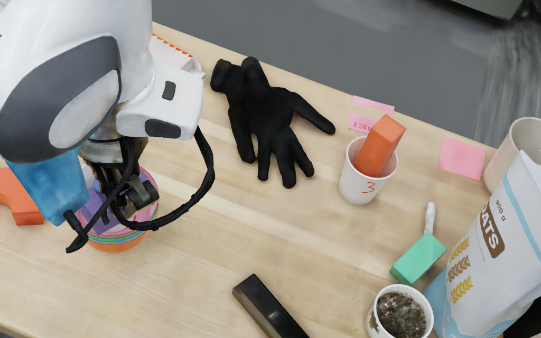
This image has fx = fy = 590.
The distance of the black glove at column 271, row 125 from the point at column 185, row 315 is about 341 mm.
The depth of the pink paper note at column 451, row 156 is 1018 mm.
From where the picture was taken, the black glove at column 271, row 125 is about 966 mm away.
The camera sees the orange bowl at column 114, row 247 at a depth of 789 mm.
